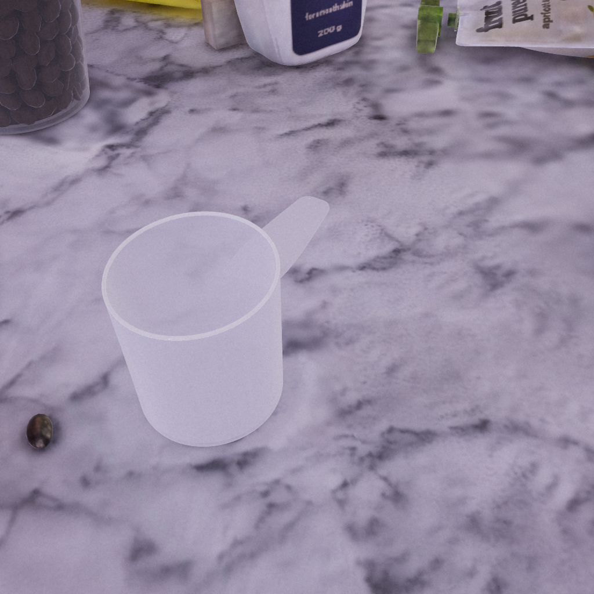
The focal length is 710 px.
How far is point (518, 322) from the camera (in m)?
0.231
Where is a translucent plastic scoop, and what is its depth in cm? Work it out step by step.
Pixel: (170, 292)
Edge pixels: (165, 436), (223, 212)
Span in the image = sqrt((223 - 165)**2 + (436 - 212)**2) = 231 px
Physical span ~ 6.5 cm
Depth = focal length * physical span / span in the image = 710 * 6.5 / 231 = 20.0 cm
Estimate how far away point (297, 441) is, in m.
0.201
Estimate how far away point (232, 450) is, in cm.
20.0
